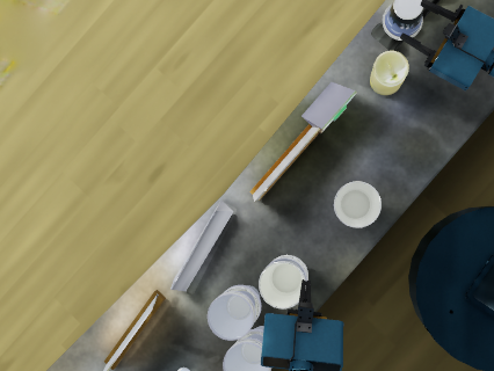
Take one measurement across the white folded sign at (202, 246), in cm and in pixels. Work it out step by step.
Real size ~ 22.7 cm
Opposite edges: (177, 289), (227, 205)
Size in the image = sqrt((227 - 177)**2 + (289 - 205)**2) = 98 px
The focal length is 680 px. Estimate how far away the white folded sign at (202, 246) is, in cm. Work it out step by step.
Distance from the camera = focal length * real size / size in the image = 680 * 22.7 / 98 = 157.5 cm
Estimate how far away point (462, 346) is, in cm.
230.1
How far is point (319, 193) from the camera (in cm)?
160.3
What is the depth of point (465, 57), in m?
1.336
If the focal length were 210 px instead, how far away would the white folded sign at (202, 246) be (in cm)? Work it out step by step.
Distance from the camera = focal length * real size / size in the image = 210 * 22.7 / 98 = 48.6 cm
